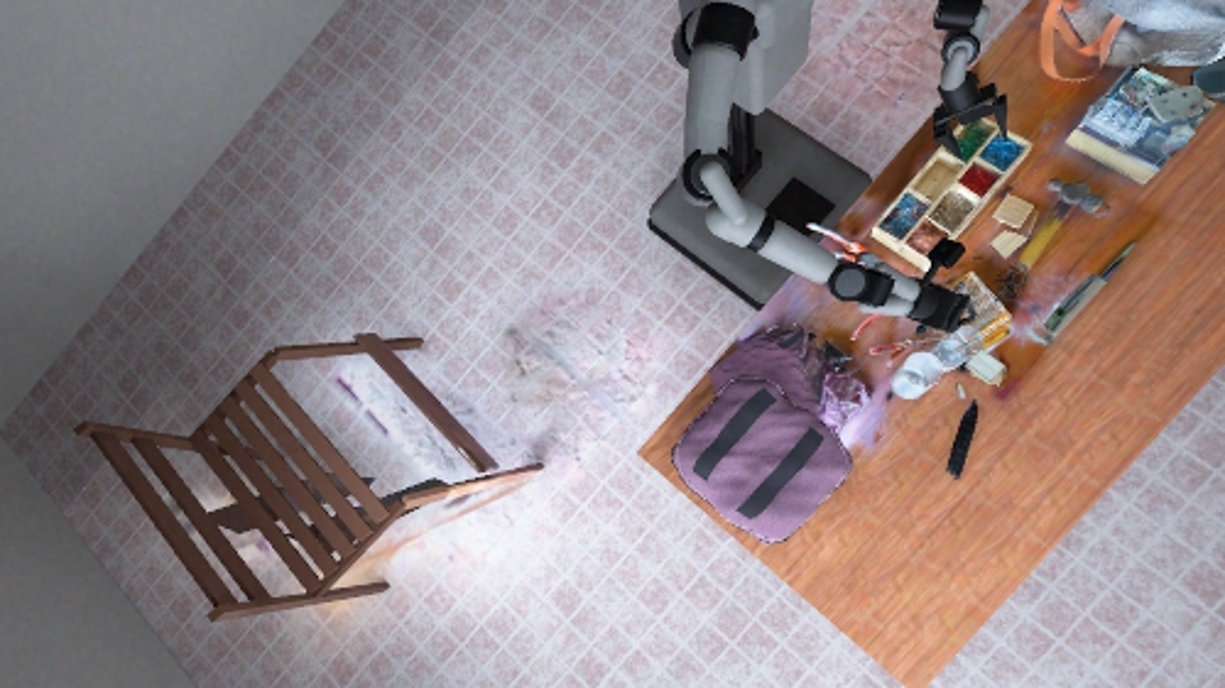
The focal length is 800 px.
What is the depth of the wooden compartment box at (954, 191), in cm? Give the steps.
Actual size ≈ 14.2 cm
Endpoints: (923, 165), (977, 211)
Size in the image = sqrt((977 - 923)^2 + (211 - 165)^2) = 71 px
Depth = focal length * actual size / size in the image = 800 * 14.2 / 71 = 160.0 cm
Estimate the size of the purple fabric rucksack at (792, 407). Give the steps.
Actual size ≈ 42.7 cm
Endpoints: (710, 504), (840, 352)
Size in the image = sqrt((840 - 710)^2 + (504 - 352)^2) = 200 px
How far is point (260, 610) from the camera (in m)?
1.996
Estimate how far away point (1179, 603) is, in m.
2.072
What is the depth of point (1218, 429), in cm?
210.8
